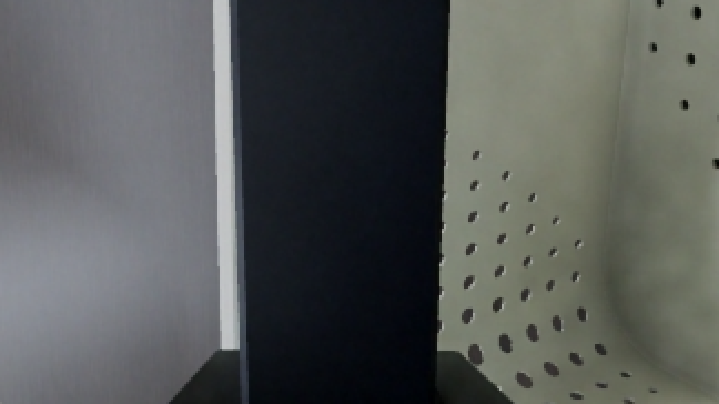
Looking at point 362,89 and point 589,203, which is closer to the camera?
point 362,89

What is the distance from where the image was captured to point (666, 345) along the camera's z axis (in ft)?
1.411

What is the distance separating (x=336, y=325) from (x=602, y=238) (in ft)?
1.125

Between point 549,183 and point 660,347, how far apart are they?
6.8 cm

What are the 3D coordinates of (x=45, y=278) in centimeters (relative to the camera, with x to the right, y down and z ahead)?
(-20.7, 5.0, 87.1)

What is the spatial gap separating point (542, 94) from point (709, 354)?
3.85 inches

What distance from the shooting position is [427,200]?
9.8 centimetres

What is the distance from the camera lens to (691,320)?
419mm

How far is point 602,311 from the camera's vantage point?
44.0 centimetres

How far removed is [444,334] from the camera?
409 mm

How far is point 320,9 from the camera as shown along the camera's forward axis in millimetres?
92

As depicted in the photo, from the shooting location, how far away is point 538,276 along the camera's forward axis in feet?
1.394

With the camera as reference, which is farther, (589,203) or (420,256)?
(589,203)

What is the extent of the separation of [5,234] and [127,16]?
0.279 metres

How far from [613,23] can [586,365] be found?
109 mm

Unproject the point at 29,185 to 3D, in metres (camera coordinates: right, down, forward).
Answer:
(-0.213, -0.011, 0.855)

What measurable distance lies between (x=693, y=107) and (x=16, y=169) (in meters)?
0.570

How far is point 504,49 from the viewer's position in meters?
0.384

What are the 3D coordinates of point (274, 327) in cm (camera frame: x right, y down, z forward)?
(-0.7, 1.0, 10.2)

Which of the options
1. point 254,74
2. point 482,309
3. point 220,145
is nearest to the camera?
point 254,74

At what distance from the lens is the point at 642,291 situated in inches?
17.06

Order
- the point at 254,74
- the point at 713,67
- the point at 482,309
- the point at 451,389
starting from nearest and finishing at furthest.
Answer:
the point at 254,74, the point at 451,389, the point at 713,67, the point at 482,309
